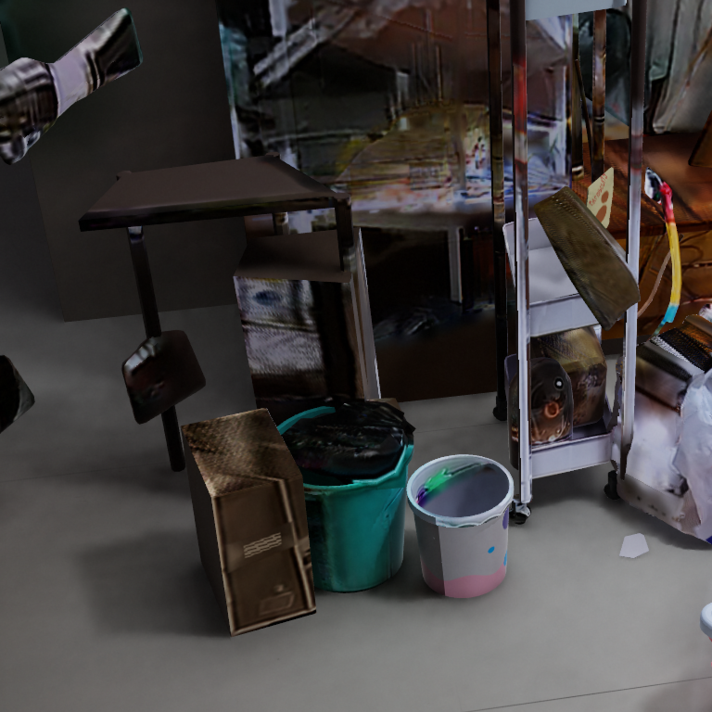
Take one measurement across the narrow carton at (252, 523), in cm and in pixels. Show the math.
True span ≈ 35.8 cm
Endpoints: (235, 413), (268, 626)
Span in pixels = √((268 − 235)² + (626 − 413)²) = 216 px
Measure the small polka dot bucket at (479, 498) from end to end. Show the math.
True span ≈ 24.5 cm
Endpoints: (460, 454), (460, 597)
Span in pixels = 597 − 454 = 143 px
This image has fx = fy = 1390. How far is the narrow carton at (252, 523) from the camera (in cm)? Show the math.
Depth = focal length × true span / span in pixels = 1390 × 35.8 / 216 = 230.4 cm
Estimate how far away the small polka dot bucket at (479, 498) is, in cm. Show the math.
Depth = focal length × true span / span in pixels = 1390 × 24.5 / 143 = 238.1 cm
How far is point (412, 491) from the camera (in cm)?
234.8
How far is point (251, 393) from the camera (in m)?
2.95
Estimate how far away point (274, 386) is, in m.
2.44
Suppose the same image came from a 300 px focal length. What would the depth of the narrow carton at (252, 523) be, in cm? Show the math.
Depth = focal length × true span / span in pixels = 300 × 35.8 / 216 = 49.7 cm
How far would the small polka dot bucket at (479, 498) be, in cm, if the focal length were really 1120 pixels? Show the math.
Depth = focal length × true span / span in pixels = 1120 × 24.5 / 143 = 191.9 cm
